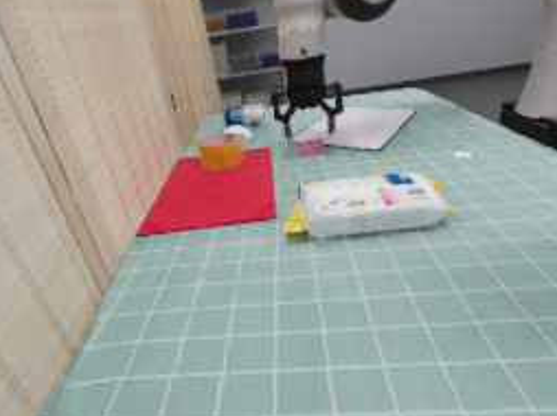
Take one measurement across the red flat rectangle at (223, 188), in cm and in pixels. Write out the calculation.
Actual size ≈ 22.6 cm
Edges: (155, 198), (273, 182)
Apparent size = √((273 − 155)² + (198 − 182)²) = 119 px
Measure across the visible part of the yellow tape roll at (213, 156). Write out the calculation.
Actual size ≈ 8.8 cm
Edges: (200, 154), (240, 146)
Apparent size = √((240 − 200)² + (154 − 146)²) = 41 px
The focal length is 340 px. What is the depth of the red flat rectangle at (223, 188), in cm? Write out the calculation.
Distance from the camera = focal length × actual size ÷ apparent size = 340 × 22.6 ÷ 119 = 64.6 cm
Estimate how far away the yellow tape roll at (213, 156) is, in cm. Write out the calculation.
Distance from the camera = focal length × actual size ÷ apparent size = 340 × 8.8 ÷ 41 = 73.0 cm
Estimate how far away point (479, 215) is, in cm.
45.7
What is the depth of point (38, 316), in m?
0.35
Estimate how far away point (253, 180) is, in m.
0.65
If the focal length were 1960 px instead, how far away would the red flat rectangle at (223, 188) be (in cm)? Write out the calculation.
Distance from the camera = focal length × actual size ÷ apparent size = 1960 × 22.6 ÷ 119 = 372.2 cm
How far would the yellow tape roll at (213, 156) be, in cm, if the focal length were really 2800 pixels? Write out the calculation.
Distance from the camera = focal length × actual size ÷ apparent size = 2800 × 8.8 ÷ 41 = 601.0 cm
